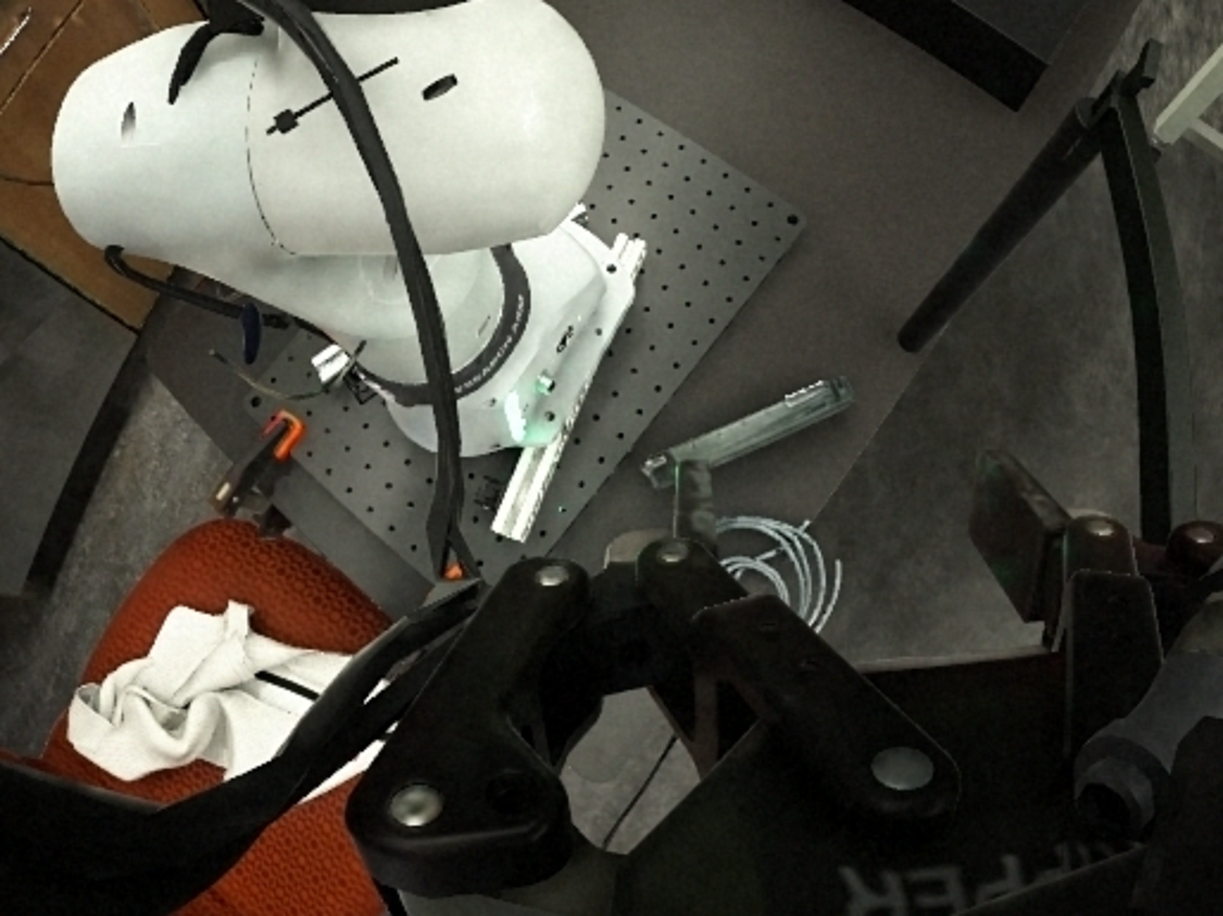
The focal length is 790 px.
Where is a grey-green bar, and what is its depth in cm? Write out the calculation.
Location: (819, 408)
Edges: (650, 476), (850, 388)
Span in the image = √((850 - 650)² + (476 - 388)²) = 219 px
Real span ≈ 17.8 cm
Distance from the camera = focal length · real span / span in the image = 790 · 17.8 / 219 = 64.2 cm
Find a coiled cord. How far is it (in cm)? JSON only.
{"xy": [748, 522], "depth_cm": 61.7}
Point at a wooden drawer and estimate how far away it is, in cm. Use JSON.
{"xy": [24, 10], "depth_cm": 79.3}
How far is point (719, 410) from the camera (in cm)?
66.4
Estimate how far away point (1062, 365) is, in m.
1.49
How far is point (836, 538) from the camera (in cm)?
138.3
